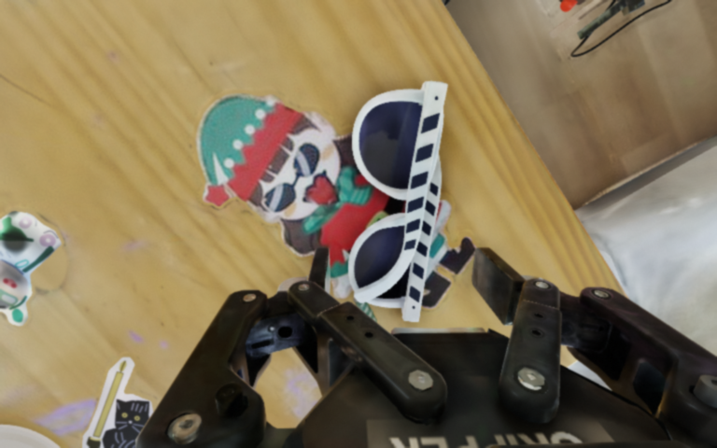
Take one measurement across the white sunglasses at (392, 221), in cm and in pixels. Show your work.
True size: about 11.5 cm
Endpoints: (387, 306), (400, 89)
Size in pixels = sqrt((400 - 387)^2 + (306 - 89)^2) = 217 px
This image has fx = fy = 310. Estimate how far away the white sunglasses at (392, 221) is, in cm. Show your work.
Depth = focal length * true size / size in pixels = 310 * 11.5 / 217 = 16.4 cm
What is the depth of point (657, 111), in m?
1.11
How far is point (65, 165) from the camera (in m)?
0.16
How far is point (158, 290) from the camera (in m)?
0.17
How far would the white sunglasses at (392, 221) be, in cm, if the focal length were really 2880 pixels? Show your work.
Depth = focal length * true size / size in pixels = 2880 * 11.5 / 217 = 152.6 cm
